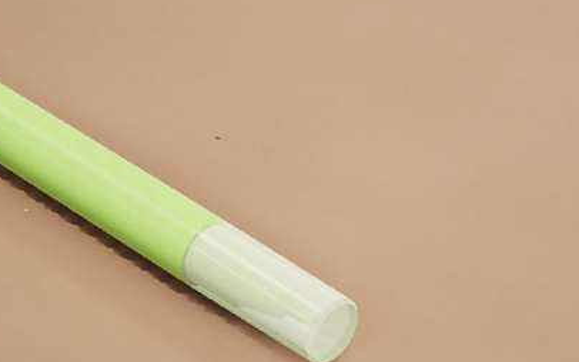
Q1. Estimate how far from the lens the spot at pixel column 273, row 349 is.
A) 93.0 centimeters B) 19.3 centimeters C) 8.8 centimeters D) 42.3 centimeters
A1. D)

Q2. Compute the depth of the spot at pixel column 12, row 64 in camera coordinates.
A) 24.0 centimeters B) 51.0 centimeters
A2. B)

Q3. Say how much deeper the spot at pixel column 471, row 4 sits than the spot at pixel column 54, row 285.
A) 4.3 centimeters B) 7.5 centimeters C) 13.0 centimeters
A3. C)

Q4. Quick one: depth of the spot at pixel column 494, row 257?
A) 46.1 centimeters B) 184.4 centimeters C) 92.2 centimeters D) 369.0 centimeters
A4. A)

